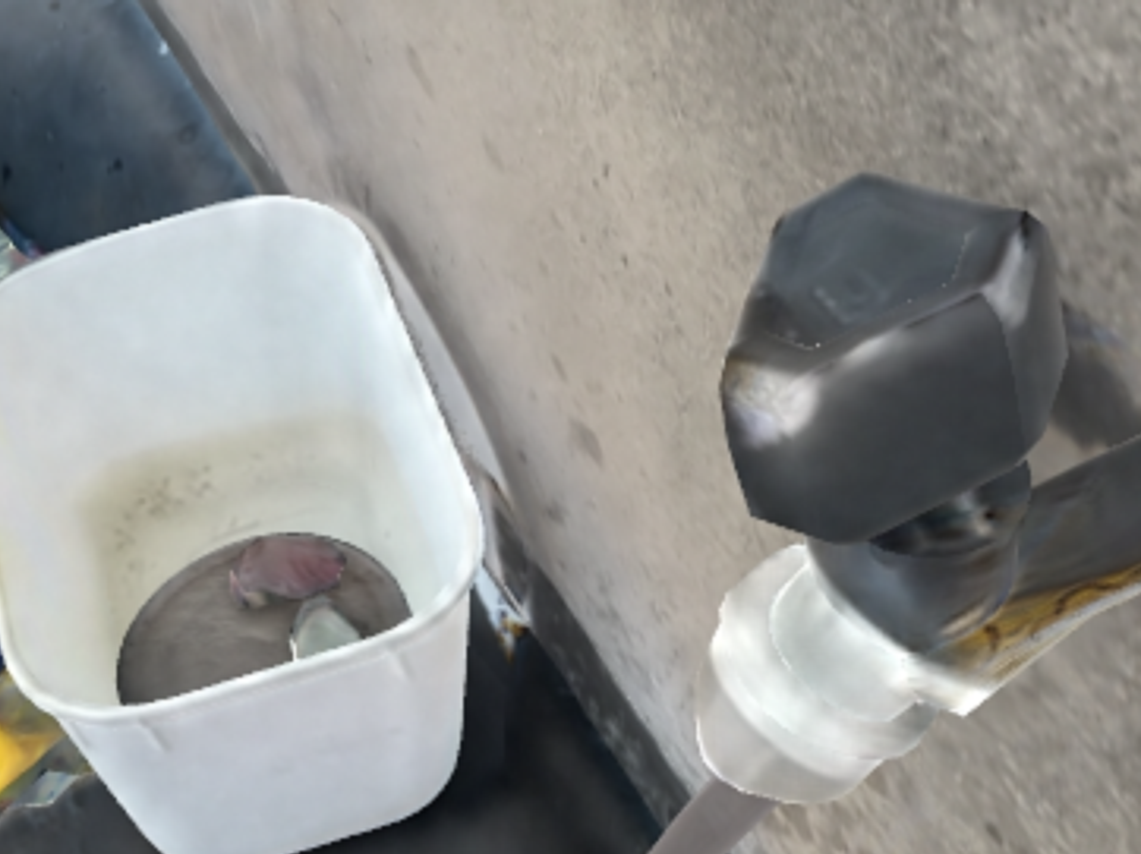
Input: Estimate how far from the lens the dark grey tap handle near (874, 423) is.
1: 3.4 inches
2: 6.5 inches
3: 12.4 inches
4: 23.7 inches
Output: 2
Input: Grasp planning: width of the dark grey tap handle near (874, 423)?
1: 0.6 inches
2: 1.1 inches
Output: 2
Input: what depth is the small pink chunk near (269, 575) at
1: 24.2 inches
2: 50.4 inches
Output: 1
